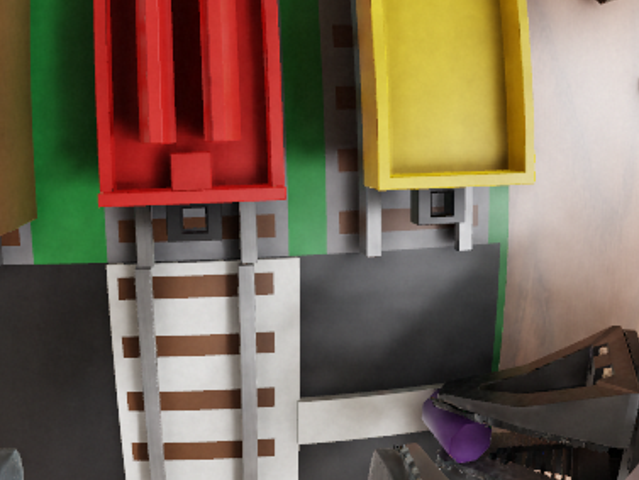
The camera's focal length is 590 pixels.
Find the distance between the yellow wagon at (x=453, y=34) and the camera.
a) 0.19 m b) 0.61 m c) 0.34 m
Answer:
a
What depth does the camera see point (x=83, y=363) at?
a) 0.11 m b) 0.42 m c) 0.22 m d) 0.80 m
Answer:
c
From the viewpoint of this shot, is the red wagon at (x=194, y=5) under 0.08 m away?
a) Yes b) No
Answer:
b
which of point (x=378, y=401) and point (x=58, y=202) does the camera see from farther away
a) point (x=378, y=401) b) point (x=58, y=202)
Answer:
a
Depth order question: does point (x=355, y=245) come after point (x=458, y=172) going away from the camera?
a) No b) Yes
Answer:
b
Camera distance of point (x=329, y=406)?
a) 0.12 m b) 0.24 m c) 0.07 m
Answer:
b
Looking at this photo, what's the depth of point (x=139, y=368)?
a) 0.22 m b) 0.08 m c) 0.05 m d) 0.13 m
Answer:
a
